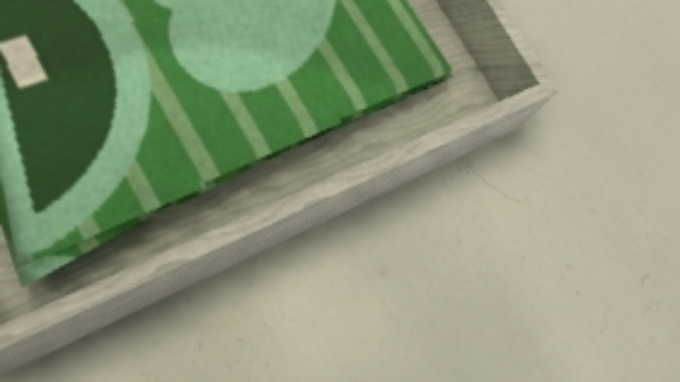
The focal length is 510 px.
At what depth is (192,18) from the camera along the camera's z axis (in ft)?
0.854

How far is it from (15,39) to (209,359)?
163mm

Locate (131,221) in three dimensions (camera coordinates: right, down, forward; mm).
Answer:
(-88, 16, 226)

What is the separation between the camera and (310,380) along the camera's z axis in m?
0.231

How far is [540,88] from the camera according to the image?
266mm

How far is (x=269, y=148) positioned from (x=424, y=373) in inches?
5.23

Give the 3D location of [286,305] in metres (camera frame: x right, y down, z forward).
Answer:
(-0.024, 0.058, 0.242)

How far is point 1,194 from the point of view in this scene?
22.0cm

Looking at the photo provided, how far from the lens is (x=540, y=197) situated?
0.944ft

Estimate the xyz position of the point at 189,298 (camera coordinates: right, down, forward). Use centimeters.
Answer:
(-6.8, 5.2, 23.7)

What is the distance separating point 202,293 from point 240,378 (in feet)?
0.142

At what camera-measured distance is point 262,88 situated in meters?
0.254

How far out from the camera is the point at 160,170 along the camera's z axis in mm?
230

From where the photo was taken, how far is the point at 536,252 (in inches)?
10.78

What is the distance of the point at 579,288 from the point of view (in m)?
0.270
